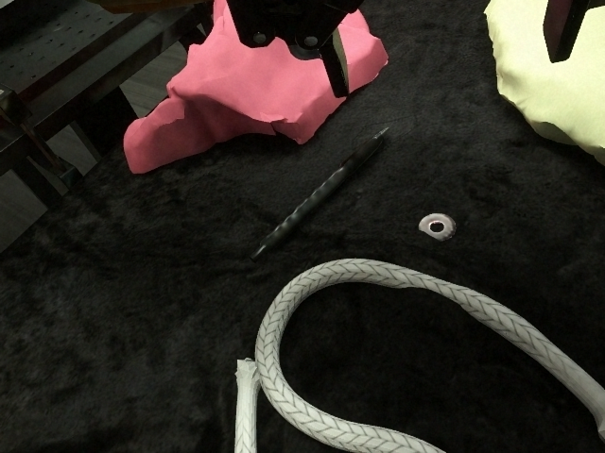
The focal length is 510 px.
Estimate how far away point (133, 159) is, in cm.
41.5
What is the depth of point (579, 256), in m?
0.285
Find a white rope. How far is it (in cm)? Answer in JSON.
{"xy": [332, 271], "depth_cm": 30.2}
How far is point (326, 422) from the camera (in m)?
0.246
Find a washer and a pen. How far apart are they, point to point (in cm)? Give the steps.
Washer: pixel (440, 218), depth ~ 32.2 cm
Pen: pixel (361, 154), depth ~ 36.4 cm
Offset in the image plane ~ 6.5 cm
Depth offset = 36.4 - 32.2 = 4.2 cm
Straight-line distance = sqrt(offset in the image plane**2 + depth offset**2) = sqrt(6.5**2 + 4.2**2) = 7.7 cm
